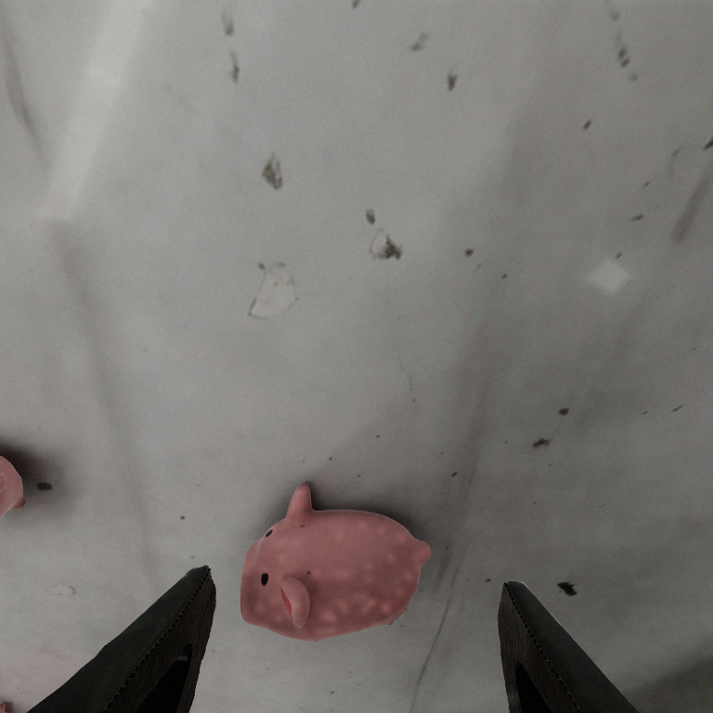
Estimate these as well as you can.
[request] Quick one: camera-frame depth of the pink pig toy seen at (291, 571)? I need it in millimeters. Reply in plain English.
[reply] The estimated depth of the pink pig toy seen at (291, 571) from the camera is 98 millimetres.
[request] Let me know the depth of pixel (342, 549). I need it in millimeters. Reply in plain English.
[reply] The picture puts pixel (342, 549) at a depth of 102 millimetres.
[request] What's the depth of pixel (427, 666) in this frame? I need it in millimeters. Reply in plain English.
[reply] The camera is separated from pixel (427, 666) by 160 millimetres.
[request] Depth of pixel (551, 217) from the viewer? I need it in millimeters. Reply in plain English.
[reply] The range from the camera to pixel (551, 217) is 77 millimetres.
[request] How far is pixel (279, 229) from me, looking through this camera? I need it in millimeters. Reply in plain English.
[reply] Along the camera's viewing axis, pixel (279, 229) is 80 millimetres out.
